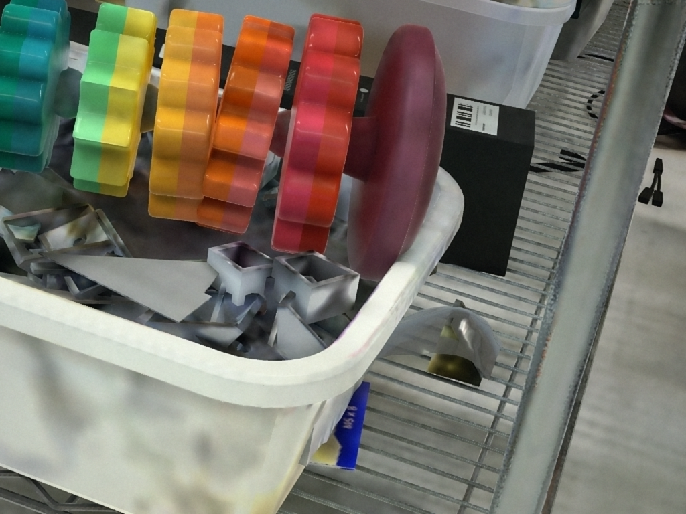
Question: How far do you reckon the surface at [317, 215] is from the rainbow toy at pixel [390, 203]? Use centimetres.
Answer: 4.1

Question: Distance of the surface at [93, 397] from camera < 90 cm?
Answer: yep

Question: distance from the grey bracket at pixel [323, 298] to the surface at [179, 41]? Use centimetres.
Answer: 16.7

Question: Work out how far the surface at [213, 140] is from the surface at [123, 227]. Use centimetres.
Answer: 12.8

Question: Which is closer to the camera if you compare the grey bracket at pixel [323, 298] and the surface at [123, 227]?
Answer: grey bracket at pixel [323, 298]

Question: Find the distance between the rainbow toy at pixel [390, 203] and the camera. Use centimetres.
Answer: 67.6

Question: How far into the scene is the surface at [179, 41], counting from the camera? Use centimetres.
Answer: 67.9

